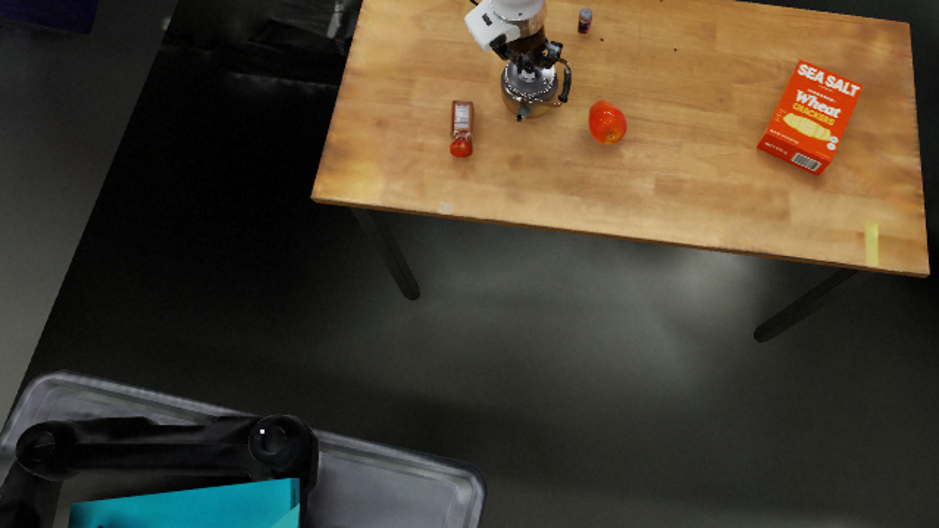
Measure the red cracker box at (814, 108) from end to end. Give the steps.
Real span: about 20.5 cm
Edges: (789, 163), (831, 72)
Apparent span = sqrt((831 - 789)^2 + (163 - 72)^2) = 100 px
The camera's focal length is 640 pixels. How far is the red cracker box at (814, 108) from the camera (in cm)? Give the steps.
Distance = focal length * real span / apparent span = 640 * 20.5 / 100 = 131.2 cm
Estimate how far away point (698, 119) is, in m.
1.319
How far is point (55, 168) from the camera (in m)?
2.052
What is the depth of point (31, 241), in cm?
196.9
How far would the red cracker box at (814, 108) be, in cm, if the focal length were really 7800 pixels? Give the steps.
Distance = focal length * real span / apparent span = 7800 * 20.5 / 100 = 1599.0 cm
